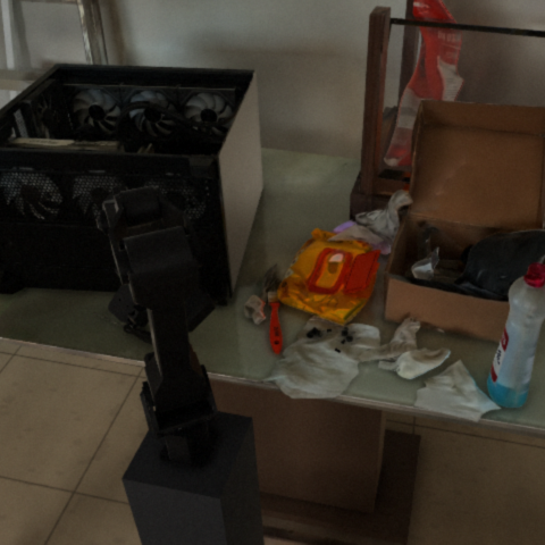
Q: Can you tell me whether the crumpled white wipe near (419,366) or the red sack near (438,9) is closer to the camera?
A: The crumpled white wipe.
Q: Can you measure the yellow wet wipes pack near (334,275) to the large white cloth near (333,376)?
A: 22.8 cm.
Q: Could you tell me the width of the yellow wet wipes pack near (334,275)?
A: 16.0 cm.
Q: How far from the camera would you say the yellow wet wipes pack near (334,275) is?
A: 117.7 cm.
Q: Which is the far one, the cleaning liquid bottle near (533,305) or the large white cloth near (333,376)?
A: The large white cloth.
